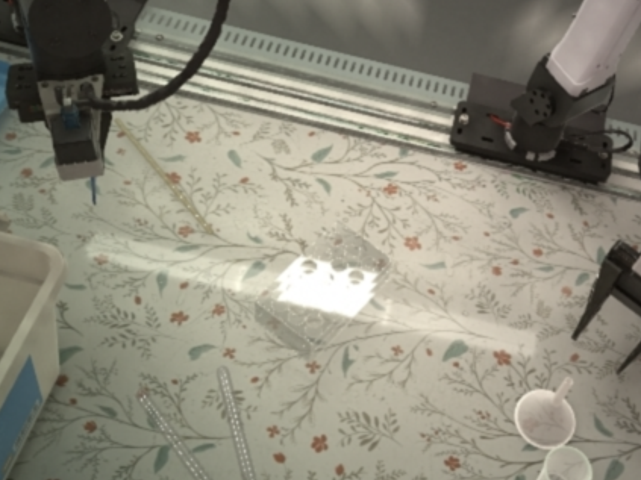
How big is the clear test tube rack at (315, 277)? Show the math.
Physical size ~ 13.6 cm
Edges: (277, 337), (368, 240)
Size in pixels = sqrt((368 - 277)**2 + (337 - 240)**2) = 133 px
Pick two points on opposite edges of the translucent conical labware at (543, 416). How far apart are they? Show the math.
Physical size ~ 5.8 cm
Edges: (542, 389), (546, 449)
Size in pixels = sqrt((546 - 542)**2 + (449 - 389)**2) = 60 px
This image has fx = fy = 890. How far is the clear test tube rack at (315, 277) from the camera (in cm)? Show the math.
Distance = focal length * physical size / size in pixels = 890 * 13.6 / 133 = 91.0 cm
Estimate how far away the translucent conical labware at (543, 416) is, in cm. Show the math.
Distance = focal length * physical size / size in pixels = 890 * 5.8 / 60 = 86.0 cm
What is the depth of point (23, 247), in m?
0.72
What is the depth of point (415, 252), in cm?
98.3
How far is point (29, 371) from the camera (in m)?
0.74
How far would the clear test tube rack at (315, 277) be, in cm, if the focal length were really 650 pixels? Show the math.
Distance = focal length * physical size / size in pixels = 650 * 13.6 / 133 = 66.5 cm
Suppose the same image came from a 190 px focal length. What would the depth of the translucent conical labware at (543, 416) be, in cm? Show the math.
Distance = focal length * physical size / size in pixels = 190 * 5.8 / 60 = 18.4 cm
